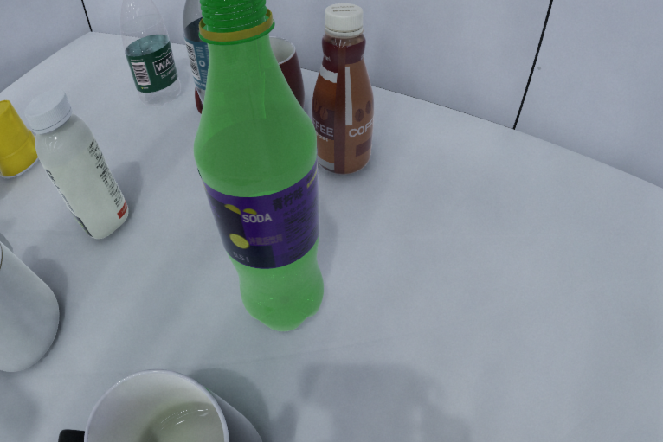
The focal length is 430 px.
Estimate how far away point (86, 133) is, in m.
0.31
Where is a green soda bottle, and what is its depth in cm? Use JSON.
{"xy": [243, 103], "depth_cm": 17.0}
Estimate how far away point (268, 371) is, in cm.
29.5
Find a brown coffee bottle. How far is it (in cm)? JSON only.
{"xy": [350, 150], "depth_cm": 39.7}
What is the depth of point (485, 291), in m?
0.34
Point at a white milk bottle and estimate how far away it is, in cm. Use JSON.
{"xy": [93, 181], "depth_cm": 33.0}
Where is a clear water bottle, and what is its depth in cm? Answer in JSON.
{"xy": [146, 21], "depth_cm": 42.7}
